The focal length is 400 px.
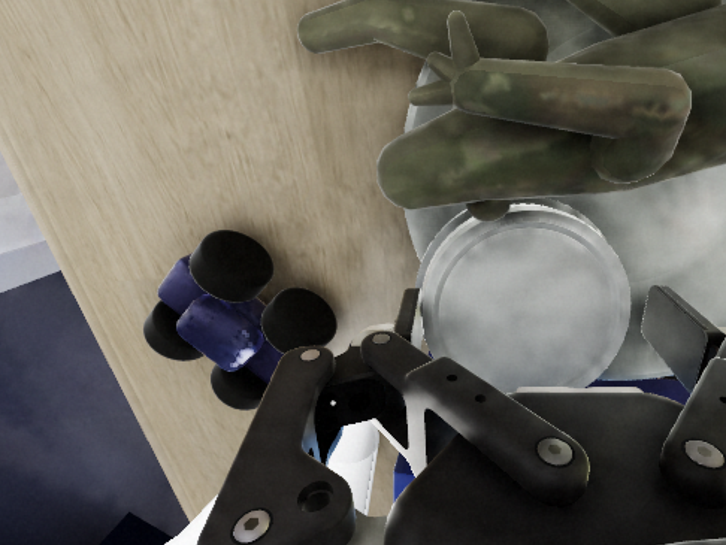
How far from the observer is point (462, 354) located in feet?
0.477

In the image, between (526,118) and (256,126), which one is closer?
(526,118)

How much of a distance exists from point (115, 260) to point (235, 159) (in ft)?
0.307

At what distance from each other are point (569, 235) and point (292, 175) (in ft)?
0.392

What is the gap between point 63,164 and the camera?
0.223m

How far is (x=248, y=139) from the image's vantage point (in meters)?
0.186

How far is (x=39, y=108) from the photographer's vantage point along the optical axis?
21.4 cm

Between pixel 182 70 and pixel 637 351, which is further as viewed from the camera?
pixel 182 70

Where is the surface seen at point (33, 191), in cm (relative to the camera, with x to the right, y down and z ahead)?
(-15.6, -4.0, 23.9)

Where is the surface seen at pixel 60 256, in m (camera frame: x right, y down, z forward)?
(-0.153, -0.008, 0.253)

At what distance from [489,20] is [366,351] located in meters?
0.098

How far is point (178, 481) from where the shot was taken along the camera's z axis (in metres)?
0.308

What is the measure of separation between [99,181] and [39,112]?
0.116 feet

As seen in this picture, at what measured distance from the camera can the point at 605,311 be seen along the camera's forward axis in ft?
0.426

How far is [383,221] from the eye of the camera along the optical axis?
0.590 ft

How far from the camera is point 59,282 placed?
163.9 centimetres

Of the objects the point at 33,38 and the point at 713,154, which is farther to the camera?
the point at 33,38
